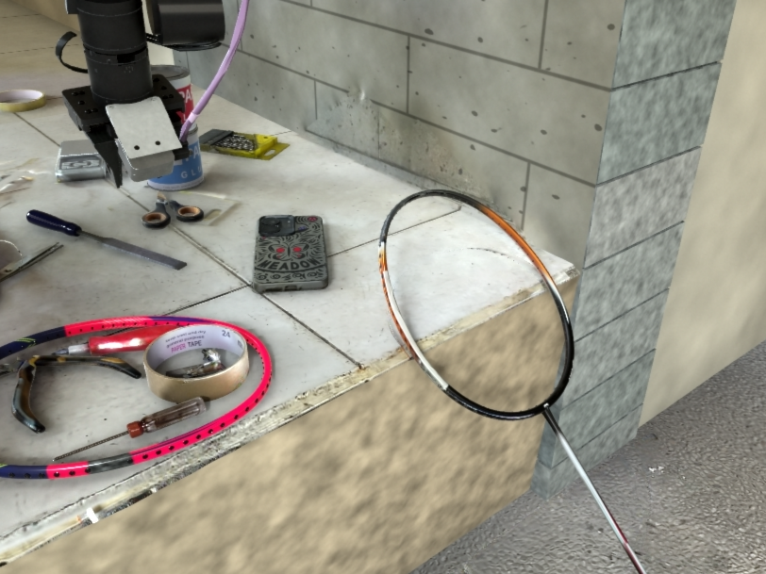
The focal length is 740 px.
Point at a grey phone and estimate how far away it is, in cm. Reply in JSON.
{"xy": [303, 240], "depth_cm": 82.8}
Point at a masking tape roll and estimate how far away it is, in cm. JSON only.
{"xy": [237, 371], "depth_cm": 61.0}
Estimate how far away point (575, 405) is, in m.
0.95
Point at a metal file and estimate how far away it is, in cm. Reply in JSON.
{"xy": [33, 214], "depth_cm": 84.5}
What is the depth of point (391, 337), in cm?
68.9
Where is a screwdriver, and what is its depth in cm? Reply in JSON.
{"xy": [163, 416], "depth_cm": 56.5}
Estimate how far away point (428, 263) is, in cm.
81.8
